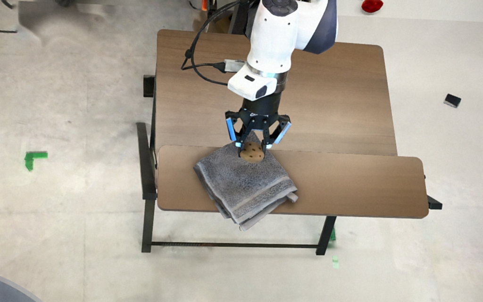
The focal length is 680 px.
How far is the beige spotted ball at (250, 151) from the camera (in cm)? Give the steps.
Actual size ≈ 4.7 cm
Endpoints: (243, 148), (263, 157)
Apparent size = sqrt((263 - 243)^2 + (157 - 148)^2) = 22 px
Depth = focal length * actual size / apparent size = 680 * 4.7 / 22 = 145.3 cm
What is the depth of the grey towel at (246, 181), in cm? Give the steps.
Actual size ≈ 18.1 cm
Endpoints: (225, 144), (265, 215)
Apparent size = sqrt((265 - 225)^2 + (215 - 144)^2) = 81 px
Depth = focal length * actual size / apparent size = 680 * 18.1 / 81 = 152.0 cm
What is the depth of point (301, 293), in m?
2.30
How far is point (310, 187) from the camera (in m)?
1.54
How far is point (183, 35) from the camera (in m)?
1.80
